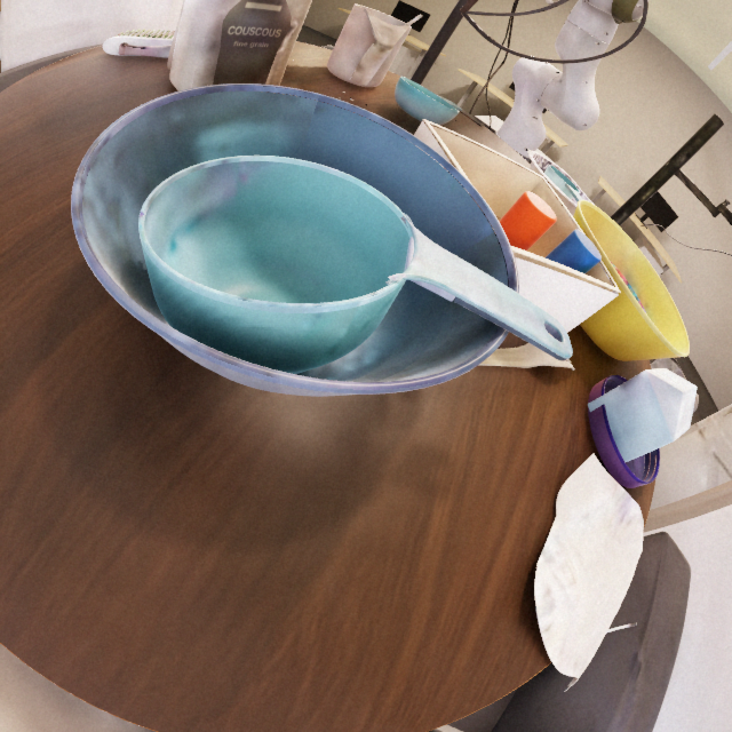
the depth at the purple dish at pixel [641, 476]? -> 8.9 inches
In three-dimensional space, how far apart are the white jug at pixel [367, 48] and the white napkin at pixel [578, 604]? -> 21.5 inches
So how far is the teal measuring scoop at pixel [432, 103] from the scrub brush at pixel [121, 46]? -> 13.8 inches
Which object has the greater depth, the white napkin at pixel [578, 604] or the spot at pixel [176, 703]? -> the white napkin at pixel [578, 604]
